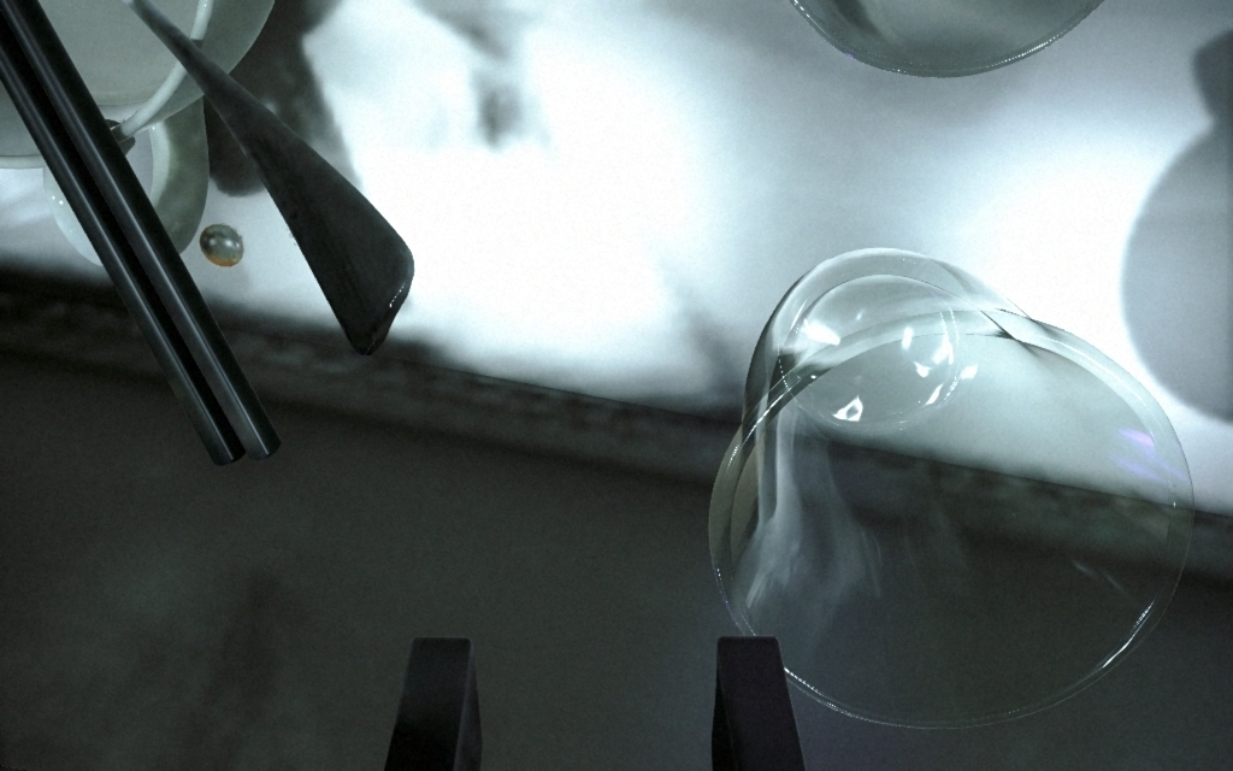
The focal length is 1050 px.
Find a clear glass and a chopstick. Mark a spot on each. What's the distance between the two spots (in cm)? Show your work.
Clear glass: pixel (1020, 469), depth: about 25.4 cm
Chopstick: pixel (76, 100), depth: about 21.5 cm
Difference across the image: about 22.3 cm
Depth difference = 25.4 - 21.5 = 3.9 cm
Straight-line distance = sqrt(difference across the image^2 + depth difference^2) = sqrt(22.3^2 + 3.9^2) = 22.6 cm
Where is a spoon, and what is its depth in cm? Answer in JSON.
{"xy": [370, 255], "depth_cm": 17.6}
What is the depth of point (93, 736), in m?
0.202
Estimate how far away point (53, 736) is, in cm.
20.0
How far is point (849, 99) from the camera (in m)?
0.282
